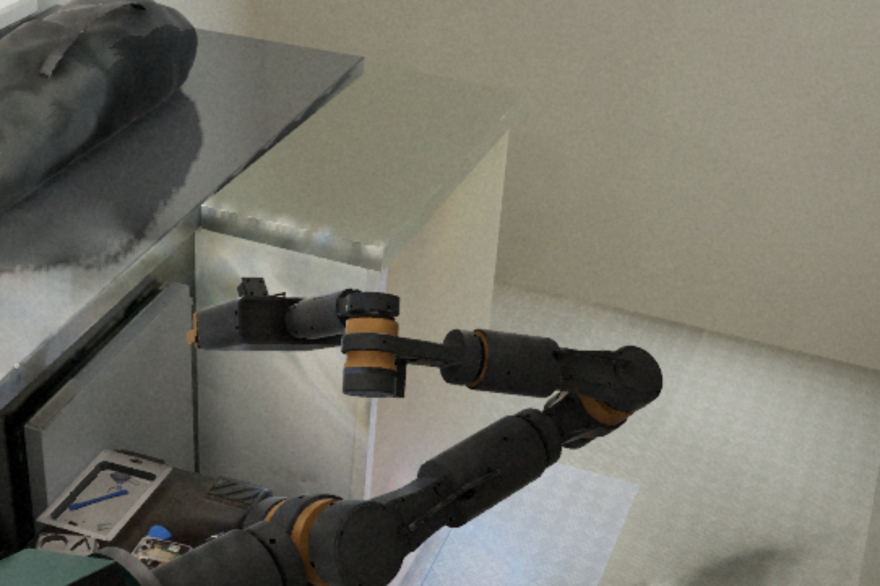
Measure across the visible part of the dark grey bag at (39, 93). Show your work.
Physical span ~ 23.8 cm
Edges: (2, 39), (82, 155)
Span in the image = sqrt((82 - 2)**2 + (155 - 39)**2) = 141 px
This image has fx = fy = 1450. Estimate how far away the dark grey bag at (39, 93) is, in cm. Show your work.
Depth = focal length * physical span / span in the image = 1450 * 23.8 / 141 = 244.8 cm
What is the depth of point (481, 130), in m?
2.686
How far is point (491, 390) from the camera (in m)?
1.438
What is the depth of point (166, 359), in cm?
227.8
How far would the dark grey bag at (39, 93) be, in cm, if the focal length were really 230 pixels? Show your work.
Depth = focal length * physical span / span in the image = 230 * 23.8 / 141 = 38.8 cm
